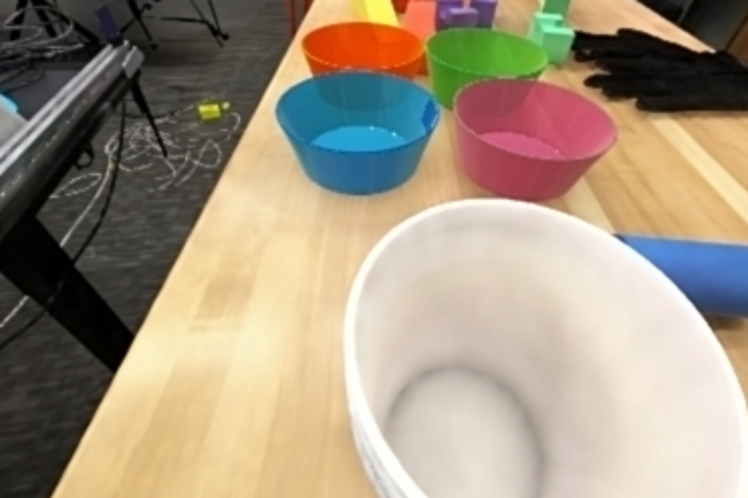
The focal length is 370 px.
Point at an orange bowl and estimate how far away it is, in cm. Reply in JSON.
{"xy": [371, 41], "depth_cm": 41.1}
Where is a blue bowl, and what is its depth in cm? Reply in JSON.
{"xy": [384, 119], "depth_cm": 33.3}
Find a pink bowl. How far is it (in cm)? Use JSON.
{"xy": [499, 132], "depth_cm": 34.3}
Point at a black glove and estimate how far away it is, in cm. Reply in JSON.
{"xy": [638, 45], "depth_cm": 49.5}
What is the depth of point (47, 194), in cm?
42.1
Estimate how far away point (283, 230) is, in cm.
24.7
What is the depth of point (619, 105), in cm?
39.8
